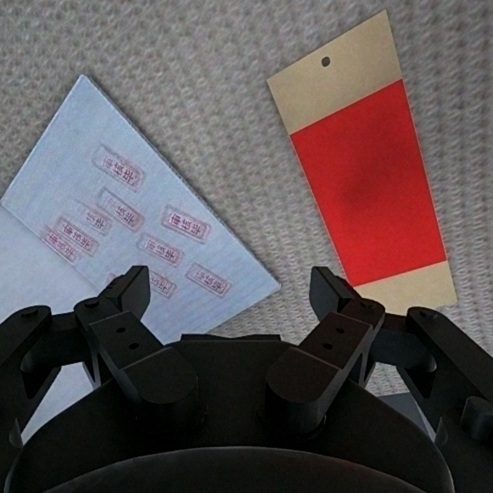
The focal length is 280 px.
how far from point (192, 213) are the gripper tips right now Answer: 0.080 m
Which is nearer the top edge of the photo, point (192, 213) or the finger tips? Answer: point (192, 213)
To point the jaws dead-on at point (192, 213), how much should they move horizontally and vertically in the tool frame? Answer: left by 0.029 m; up by 0.022 m
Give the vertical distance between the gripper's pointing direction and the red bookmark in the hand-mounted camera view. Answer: up by 0.054 m
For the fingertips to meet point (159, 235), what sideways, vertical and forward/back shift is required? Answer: left by 0.058 m; up by 0.002 m; forward by 0.081 m
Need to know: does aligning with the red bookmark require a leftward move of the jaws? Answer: nope
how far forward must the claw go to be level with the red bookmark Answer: 0.050 m
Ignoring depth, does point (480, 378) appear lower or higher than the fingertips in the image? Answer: lower
